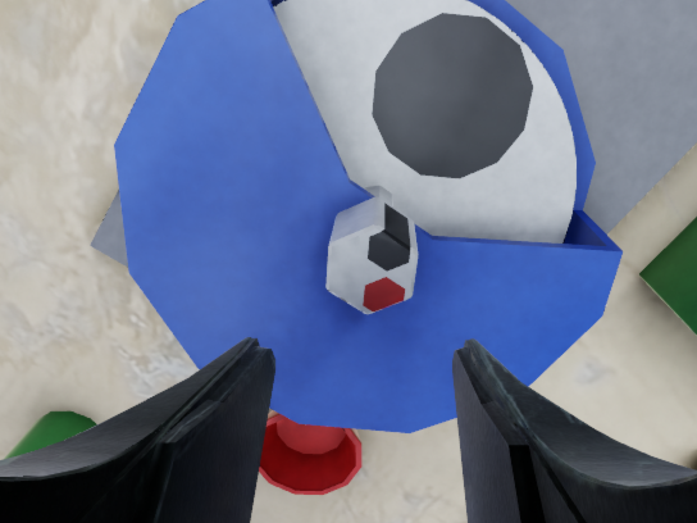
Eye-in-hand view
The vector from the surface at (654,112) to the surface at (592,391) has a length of 14.0 cm.
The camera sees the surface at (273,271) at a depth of 19.0 cm.
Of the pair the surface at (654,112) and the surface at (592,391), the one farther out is the surface at (592,391).
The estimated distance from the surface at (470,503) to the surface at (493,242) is 9.1 cm.
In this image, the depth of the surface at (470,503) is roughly 11.6 cm.
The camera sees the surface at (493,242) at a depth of 18.0 cm.
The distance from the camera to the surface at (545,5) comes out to 18.6 cm.
